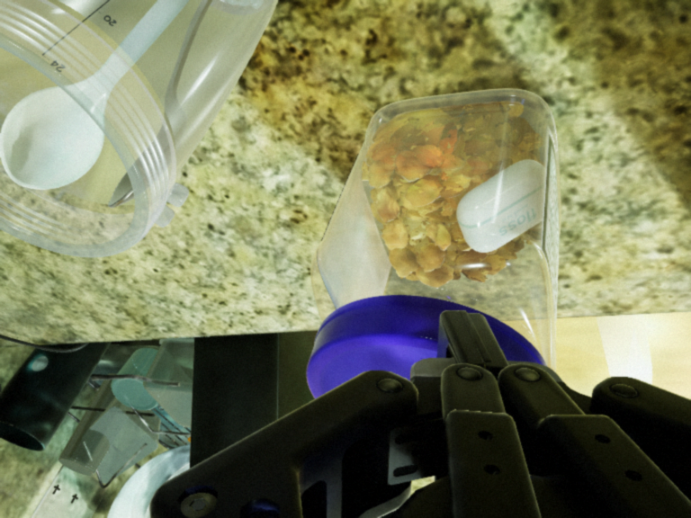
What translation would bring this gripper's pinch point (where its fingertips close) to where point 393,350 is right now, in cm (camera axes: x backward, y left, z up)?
(-6.4, 1.4, -1.3)

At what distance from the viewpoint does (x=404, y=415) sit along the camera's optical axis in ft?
0.377

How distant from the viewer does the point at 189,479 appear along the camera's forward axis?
9.0cm

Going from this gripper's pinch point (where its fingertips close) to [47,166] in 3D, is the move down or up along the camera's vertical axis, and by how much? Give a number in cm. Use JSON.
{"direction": "up", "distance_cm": 6.3}

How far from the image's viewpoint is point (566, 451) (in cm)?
9.5

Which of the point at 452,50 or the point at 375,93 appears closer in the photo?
the point at 452,50

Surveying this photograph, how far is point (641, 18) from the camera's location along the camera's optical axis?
280 millimetres

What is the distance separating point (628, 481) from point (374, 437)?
0.049 meters

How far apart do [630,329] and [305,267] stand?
1.100 ft

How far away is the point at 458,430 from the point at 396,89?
0.281 meters

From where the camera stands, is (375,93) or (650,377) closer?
(375,93)

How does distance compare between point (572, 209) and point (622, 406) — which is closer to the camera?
point (622, 406)

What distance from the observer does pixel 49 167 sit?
23.8 cm

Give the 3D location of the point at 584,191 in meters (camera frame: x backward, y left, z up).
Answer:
(-0.362, -0.152, 0.043)

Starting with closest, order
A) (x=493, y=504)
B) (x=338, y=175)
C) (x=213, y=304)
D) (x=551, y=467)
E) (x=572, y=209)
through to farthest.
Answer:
(x=493, y=504)
(x=551, y=467)
(x=572, y=209)
(x=338, y=175)
(x=213, y=304)

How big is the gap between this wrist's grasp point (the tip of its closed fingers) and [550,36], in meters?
0.203

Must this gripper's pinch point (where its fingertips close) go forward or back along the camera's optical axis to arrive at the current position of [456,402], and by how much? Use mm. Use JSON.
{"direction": "back", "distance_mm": 57}

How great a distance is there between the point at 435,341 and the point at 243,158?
0.250m

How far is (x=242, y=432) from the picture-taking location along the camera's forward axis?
0.638 m

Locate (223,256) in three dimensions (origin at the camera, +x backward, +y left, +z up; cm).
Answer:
(-51.7, 11.0, 0.2)

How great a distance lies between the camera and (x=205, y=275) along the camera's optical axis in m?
0.547

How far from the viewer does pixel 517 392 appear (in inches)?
4.65

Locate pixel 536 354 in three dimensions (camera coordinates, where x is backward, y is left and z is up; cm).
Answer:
(-24.1, -8.1, -4.0)

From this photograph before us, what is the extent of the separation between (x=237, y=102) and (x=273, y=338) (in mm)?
320

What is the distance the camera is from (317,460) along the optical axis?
3.94 inches

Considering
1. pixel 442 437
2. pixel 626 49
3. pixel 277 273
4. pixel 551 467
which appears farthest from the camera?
pixel 277 273

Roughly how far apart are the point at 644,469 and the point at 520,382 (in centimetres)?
3.6
